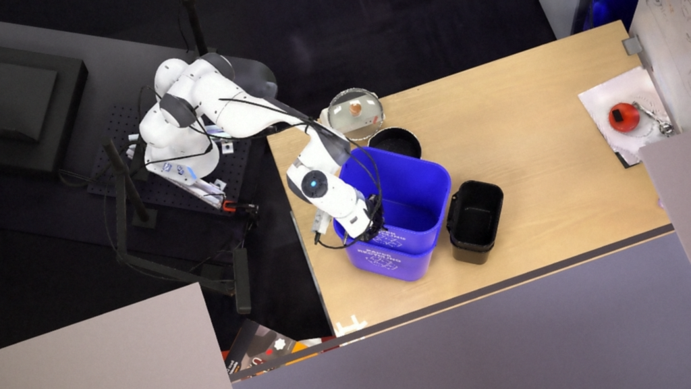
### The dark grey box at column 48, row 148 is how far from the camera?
The dark grey box at column 48, row 148 sits about 4.20 metres away.

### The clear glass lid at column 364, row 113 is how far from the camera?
The clear glass lid at column 364, row 113 sits about 4.18 metres away.

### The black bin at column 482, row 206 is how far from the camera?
The black bin at column 482, row 206 sits about 4.09 metres away.

